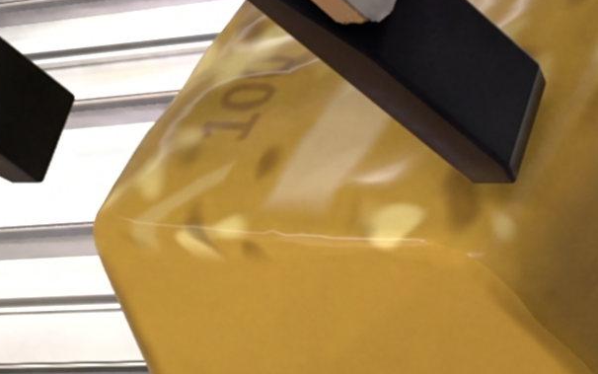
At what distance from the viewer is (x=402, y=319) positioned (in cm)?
40.1

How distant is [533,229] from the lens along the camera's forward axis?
1.272 ft

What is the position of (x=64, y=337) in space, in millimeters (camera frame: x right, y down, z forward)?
(-43, 28, 506)

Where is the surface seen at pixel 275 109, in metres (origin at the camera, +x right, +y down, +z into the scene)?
(-0.004, -0.012, 0.425)

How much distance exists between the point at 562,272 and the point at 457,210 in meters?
0.018

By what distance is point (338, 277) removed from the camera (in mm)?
402

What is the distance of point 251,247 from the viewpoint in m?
0.409

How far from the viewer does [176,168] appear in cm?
42.7

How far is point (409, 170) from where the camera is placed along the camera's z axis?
1.305 ft

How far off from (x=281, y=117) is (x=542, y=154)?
0.049 meters

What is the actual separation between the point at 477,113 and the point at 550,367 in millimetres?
49

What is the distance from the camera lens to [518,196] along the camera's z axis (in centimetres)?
38.8

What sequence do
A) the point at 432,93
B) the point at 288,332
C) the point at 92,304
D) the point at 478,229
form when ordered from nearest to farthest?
the point at 432,93 → the point at 478,229 → the point at 288,332 → the point at 92,304

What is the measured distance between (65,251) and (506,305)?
0.580ft

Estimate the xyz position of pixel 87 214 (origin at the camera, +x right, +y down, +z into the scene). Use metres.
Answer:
(-0.041, 0.005, 0.538)

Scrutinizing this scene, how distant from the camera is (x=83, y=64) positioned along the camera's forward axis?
0.590 m

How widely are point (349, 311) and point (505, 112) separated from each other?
2.01 inches

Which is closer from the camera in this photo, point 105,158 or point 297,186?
point 297,186

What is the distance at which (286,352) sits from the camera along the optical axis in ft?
1.384

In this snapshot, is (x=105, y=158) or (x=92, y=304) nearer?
(x=92, y=304)

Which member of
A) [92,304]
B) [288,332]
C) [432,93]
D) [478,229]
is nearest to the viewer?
[432,93]

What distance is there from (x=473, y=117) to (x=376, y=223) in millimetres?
36
